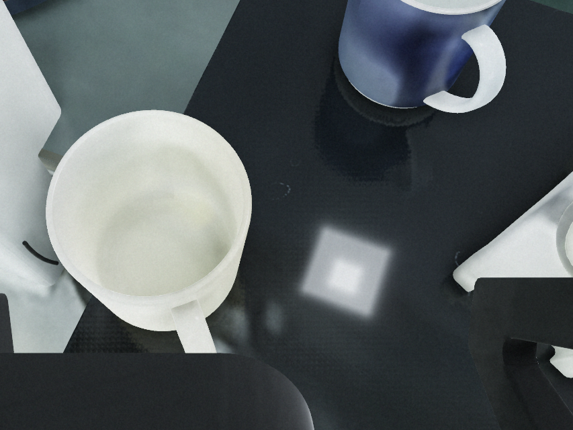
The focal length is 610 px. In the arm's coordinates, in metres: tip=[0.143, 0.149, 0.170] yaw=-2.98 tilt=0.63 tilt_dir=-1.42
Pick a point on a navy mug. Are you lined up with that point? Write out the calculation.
Navy mug: at (386, 58)
Spot straight below the gripper: (234, 396)
Gap right in the image ~ 0.080 m
Gap up in the image ~ 0.170 m
Image right, in the arm's axes = (cos(yaw), sin(yaw)) = (cos(-2.98), sin(-2.98)) = (-0.987, -0.161)
Image up, in the arm's axes = (-sin(yaw), cos(yaw)) = (0.161, -0.987)
Move = gap right * image right + gap up * image up = 0.080 * (-0.987, -0.161) + 0.170 * (0.161, -0.987) = (-0.052, -0.181) m
Goal = tip + move = (0.143, 0.149) + (-0.052, -0.181) = (0.091, -0.032) m
Distance to move = sqrt((-0.052)**2 + (-0.181)**2) = 0.188 m
Lined up (within 0.02 m)? 0.188 >= 0.02, so no
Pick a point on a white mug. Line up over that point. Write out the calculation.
White mug: at (137, 214)
Spot straight below the gripper: (234, 396)
Gap right in the image ~ -0.054 m
Gap up in the image ~ 0.097 m
Image right, in the arm's axes = (cos(yaw), sin(yaw)) = (cos(-2.98), sin(-2.98)) = (-0.987, -0.161)
Image up, in the arm's axes = (-sin(yaw), cos(yaw)) = (0.161, -0.987)
Move = gap right * image right + gap up * image up = -0.054 * (-0.987, -0.161) + 0.097 * (0.161, -0.987) = (0.069, -0.087) m
Goal = tip + move = (0.143, 0.149) + (0.069, -0.087) = (0.212, 0.062) m
Distance to move = sqrt(0.069**2 + (-0.087)**2) = 0.111 m
Already lined up (within 0.02 m)? 0.111 >= 0.02, so no
